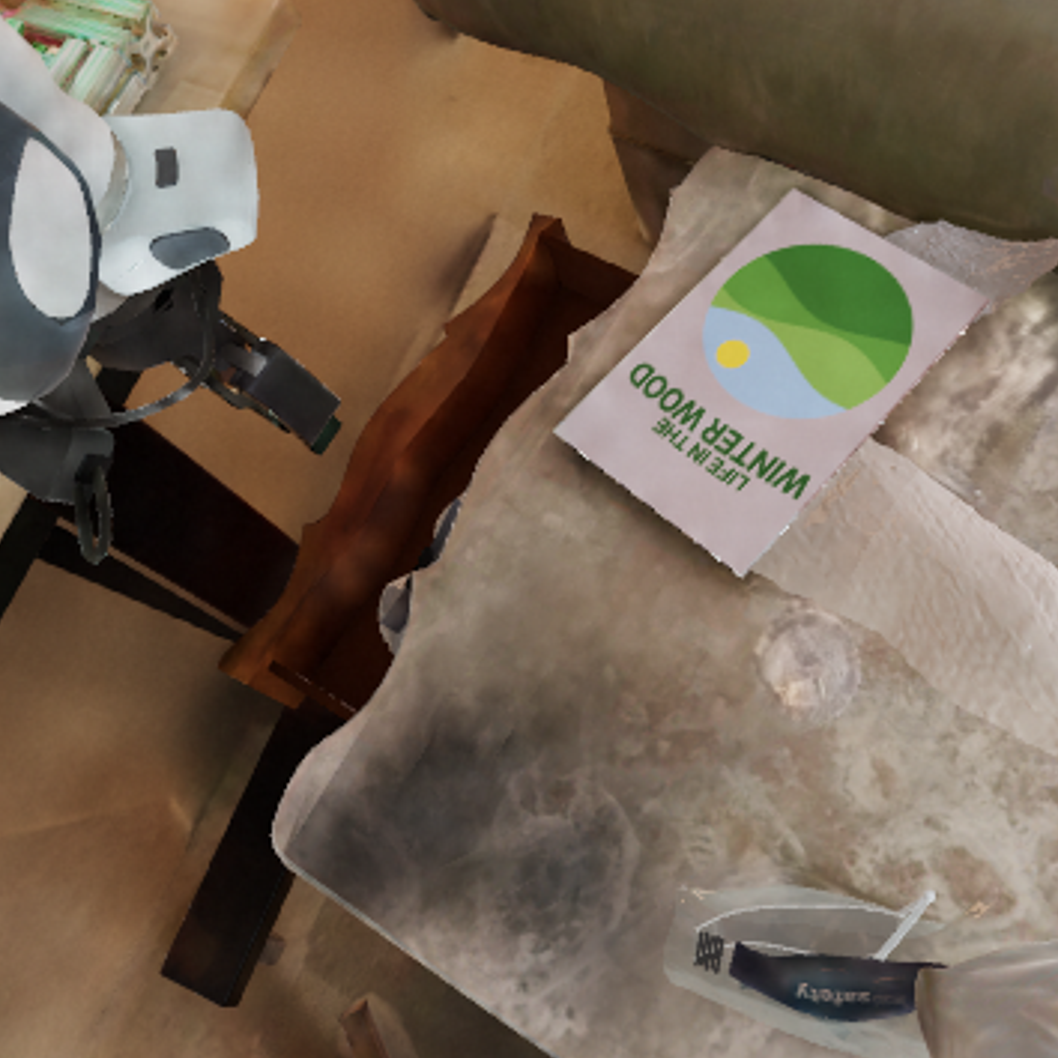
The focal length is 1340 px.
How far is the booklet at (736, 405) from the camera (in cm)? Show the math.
Physical size ≈ 22.7 cm
Opposite edges: (647, 505), (884, 241)
Apparent size = √((884 − 647)² + (505 − 241)²) = 355 px
Depth = focal length × physical size / apparent size = 1340 × 22.7 / 355 = 85.7 cm
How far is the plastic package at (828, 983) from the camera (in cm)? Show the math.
Physical size ≈ 7.5 cm
Opposite edges: (827, 1046), (830, 893)
Apparent size = √((830 − 827)² + (1046 − 893)²) = 153 px
Depth = focal length × physical size / apparent size = 1340 × 7.5 / 153 = 65.7 cm
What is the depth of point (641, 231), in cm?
154.6
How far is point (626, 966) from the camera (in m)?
0.701
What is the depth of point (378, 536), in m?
1.025
